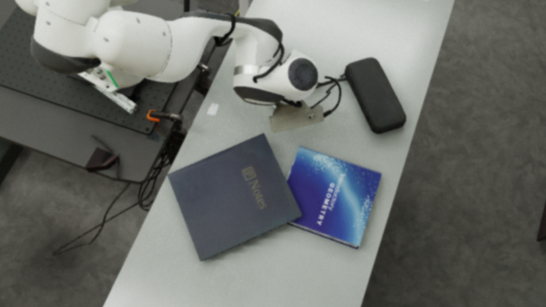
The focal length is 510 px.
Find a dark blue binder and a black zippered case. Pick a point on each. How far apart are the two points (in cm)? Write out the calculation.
Dark blue binder: pixel (228, 213), depth ≈ 132.6 cm
Black zippered case: pixel (374, 84), depth ≈ 146.6 cm
Offset in the image plane ≈ 54.1 cm
Depth offset = 146.6 - 132.6 = 14.0 cm
Distance = √(offset in the image plane² + depth offset²) = √(54.1² + 14.0²) = 55.9 cm
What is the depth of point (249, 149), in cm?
138.0
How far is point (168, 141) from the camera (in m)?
1.532
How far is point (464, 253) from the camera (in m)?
2.054
